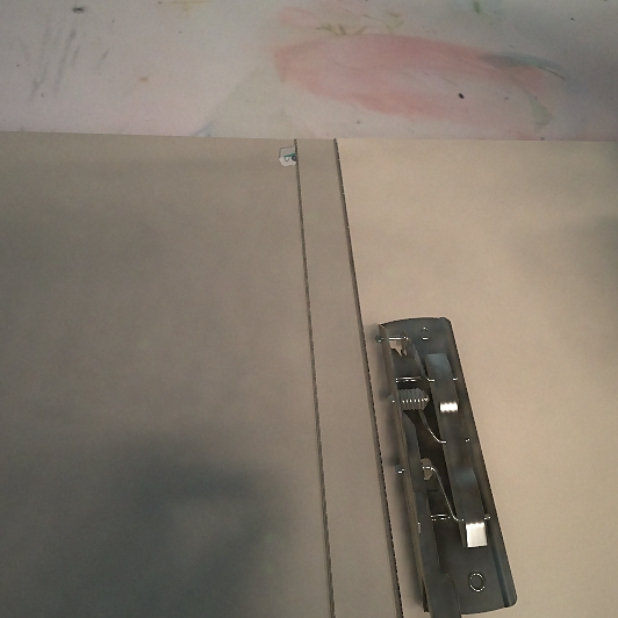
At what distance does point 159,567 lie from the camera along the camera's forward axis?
133mm

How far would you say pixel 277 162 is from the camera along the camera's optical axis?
21.3 centimetres

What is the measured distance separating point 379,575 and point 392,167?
0.572ft

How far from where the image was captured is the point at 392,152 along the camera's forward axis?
8.65 inches

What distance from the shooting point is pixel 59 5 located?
26.1cm

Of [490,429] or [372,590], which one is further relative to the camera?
[490,429]

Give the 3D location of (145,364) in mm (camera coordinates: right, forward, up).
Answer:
(-59, 162, -20)

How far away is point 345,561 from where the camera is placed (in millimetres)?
136

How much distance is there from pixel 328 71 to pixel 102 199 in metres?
0.14

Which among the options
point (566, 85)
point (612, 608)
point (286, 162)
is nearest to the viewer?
point (612, 608)

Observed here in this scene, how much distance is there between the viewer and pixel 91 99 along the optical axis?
227 millimetres

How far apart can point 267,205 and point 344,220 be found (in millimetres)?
36

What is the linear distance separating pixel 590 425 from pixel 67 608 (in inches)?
7.19

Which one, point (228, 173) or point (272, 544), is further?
point (228, 173)

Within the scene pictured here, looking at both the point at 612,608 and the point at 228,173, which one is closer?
the point at 612,608

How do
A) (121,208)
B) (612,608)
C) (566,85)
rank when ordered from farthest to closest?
(566,85) > (121,208) > (612,608)

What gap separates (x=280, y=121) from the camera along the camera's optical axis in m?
0.23

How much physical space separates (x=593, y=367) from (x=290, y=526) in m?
0.13

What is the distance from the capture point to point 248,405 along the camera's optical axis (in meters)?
0.16

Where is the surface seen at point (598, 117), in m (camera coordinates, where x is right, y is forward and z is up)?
(0.170, 0.249, 0.112)

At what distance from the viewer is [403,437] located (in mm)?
142

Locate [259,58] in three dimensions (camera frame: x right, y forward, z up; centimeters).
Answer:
(-2.8, 25.2, 14.2)

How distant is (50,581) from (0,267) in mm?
115
